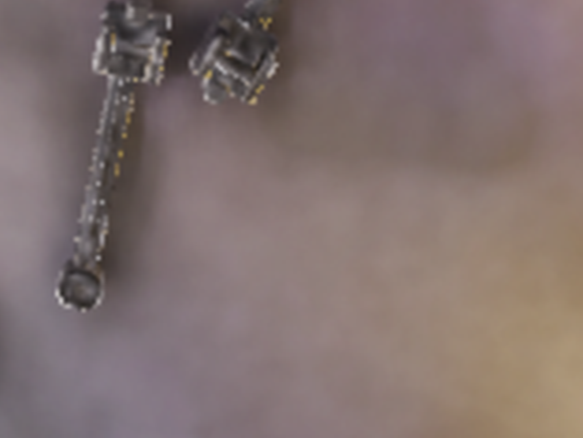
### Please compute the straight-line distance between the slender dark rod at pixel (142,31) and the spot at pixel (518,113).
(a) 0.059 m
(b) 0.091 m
a

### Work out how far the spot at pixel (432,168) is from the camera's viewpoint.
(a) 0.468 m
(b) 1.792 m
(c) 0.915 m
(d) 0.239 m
d

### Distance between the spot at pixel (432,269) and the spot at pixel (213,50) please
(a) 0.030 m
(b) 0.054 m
b

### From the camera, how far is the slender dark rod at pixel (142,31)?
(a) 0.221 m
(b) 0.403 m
a

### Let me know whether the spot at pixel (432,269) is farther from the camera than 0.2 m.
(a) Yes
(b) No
a

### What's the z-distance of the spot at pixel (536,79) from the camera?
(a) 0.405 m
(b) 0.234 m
b

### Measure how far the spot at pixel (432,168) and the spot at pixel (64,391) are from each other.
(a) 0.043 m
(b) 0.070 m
b

